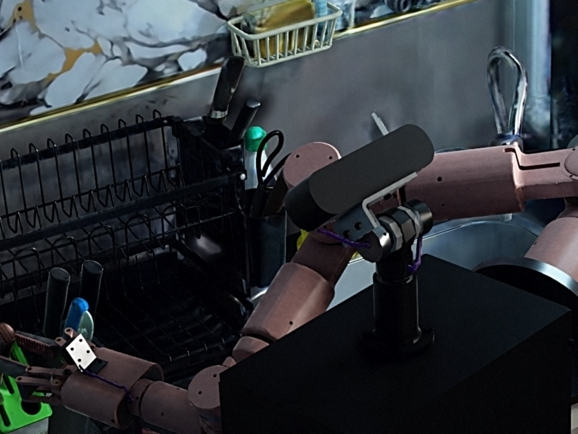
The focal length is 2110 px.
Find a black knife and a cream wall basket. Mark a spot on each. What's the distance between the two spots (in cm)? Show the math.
Black knife: at (53, 292), depth ~ 253.0 cm
Cream wall basket: at (249, 62), depth ~ 301.1 cm
Difference across the image ~ 38.4 cm
Depth difference = 301.1 - 253.0 = 48.1 cm
Distance = sqrt(difference across the image**2 + depth difference**2) = sqrt(38.4**2 + 48.1**2) = 61.5 cm
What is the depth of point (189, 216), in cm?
301.8
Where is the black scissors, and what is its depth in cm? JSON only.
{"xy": [257, 201], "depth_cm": 288.8}
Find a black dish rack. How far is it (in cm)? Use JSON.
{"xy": [181, 255], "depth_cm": 304.2}
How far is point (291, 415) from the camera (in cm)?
184.0
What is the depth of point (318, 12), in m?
3.042
